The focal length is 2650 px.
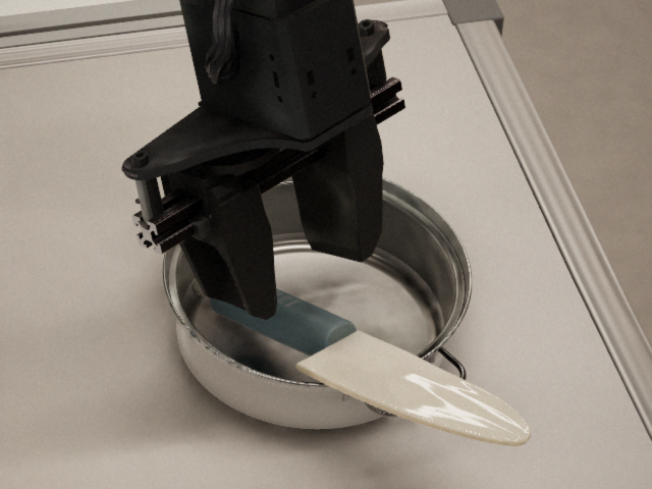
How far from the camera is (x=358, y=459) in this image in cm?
81.7

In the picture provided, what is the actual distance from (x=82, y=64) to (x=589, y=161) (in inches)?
44.68

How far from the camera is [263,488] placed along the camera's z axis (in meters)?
0.807

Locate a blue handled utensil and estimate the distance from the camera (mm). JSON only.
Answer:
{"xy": [313, 331], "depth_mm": 814}

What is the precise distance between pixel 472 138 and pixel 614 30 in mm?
1258

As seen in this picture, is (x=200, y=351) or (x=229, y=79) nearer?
(x=229, y=79)

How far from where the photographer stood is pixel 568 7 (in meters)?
2.186

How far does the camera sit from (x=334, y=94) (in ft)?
2.445

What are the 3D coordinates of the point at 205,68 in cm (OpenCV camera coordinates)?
(-3.5, -5.1, 76.3)

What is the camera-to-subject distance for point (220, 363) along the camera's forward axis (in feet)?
2.673

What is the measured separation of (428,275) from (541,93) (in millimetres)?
1254

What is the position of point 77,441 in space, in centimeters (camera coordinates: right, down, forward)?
(-7.6, 6.1, 81.7)

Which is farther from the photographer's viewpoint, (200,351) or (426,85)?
(426,85)

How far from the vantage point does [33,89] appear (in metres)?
0.938

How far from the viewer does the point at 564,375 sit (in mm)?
848

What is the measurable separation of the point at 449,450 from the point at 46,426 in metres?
0.125

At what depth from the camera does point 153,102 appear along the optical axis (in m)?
0.936

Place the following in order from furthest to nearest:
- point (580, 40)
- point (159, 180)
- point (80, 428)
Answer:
point (580, 40) > point (159, 180) > point (80, 428)
